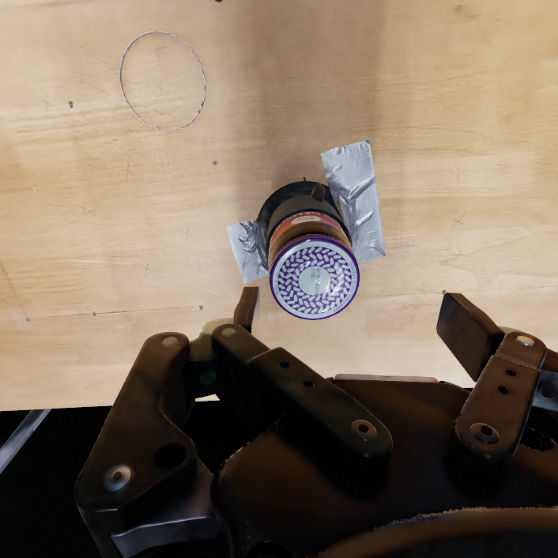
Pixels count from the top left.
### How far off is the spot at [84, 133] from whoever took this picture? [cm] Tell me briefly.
About 33.2 centimetres.

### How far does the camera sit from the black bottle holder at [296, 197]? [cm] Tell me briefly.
33.6 centimetres from the camera.

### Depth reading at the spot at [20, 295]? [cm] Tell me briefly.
Estimated at 40.5 centimetres.

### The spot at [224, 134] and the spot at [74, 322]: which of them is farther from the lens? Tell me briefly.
The spot at [74, 322] lies farther out.

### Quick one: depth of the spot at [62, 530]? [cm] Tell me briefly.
It's 57.4 centimetres away.

